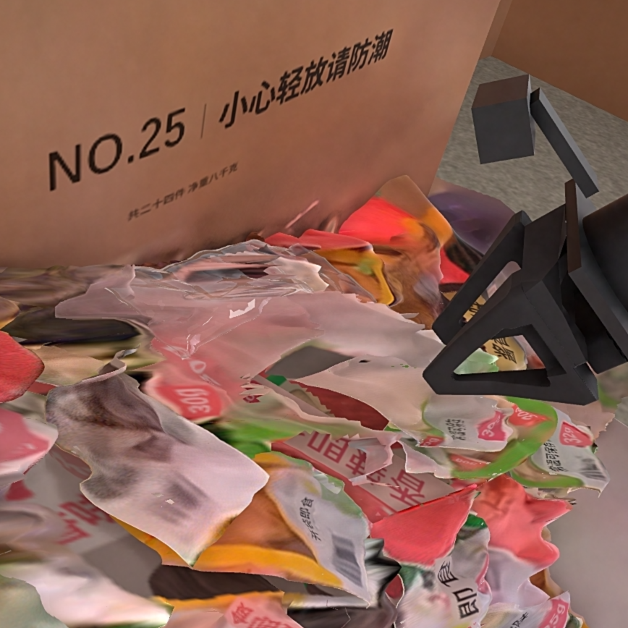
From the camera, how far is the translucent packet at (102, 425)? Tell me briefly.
Close to 0.304 m.

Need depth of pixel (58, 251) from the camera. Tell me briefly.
About 0.411 m.

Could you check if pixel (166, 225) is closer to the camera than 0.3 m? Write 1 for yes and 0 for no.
0

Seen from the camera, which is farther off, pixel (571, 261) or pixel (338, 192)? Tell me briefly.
Pixel (338, 192), by depth.

